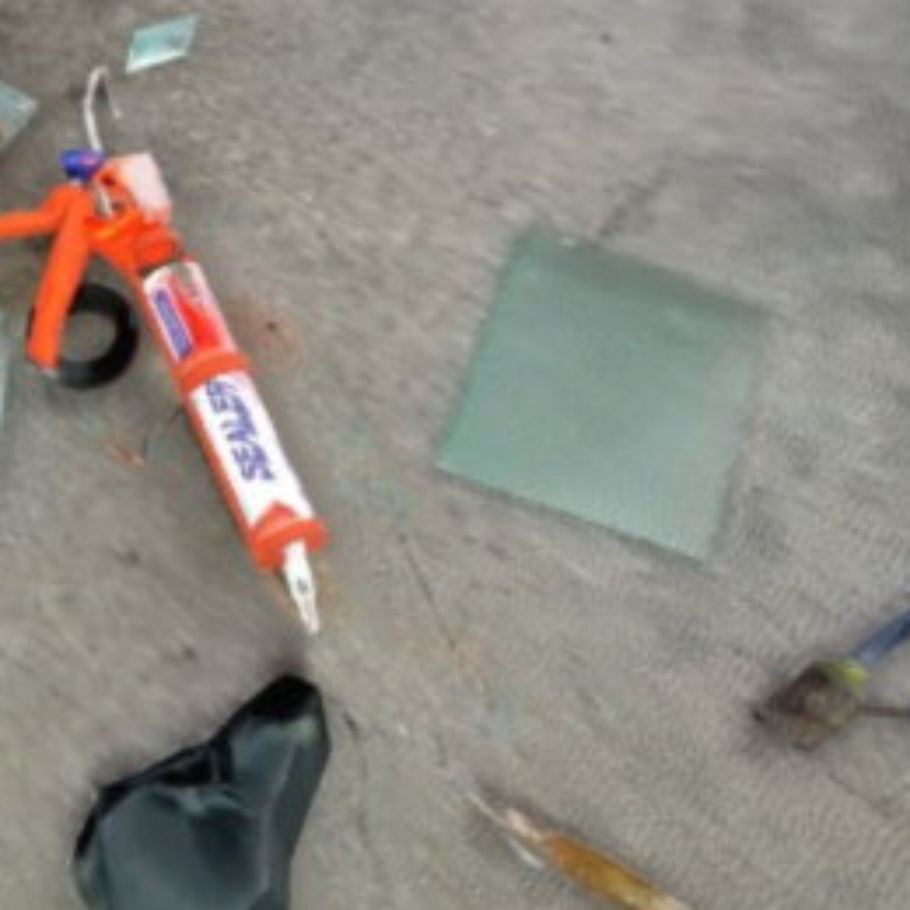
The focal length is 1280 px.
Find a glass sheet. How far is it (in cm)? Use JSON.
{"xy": [642, 460], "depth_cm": 92.8}
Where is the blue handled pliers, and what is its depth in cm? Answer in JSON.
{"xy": [792, 705], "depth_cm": 86.1}
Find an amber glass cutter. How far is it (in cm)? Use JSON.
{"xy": [631, 890], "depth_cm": 81.1}
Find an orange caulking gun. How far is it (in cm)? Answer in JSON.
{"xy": [134, 243], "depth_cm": 93.8}
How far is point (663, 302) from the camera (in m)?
0.971
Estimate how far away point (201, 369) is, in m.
0.892
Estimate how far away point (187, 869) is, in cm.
78.6
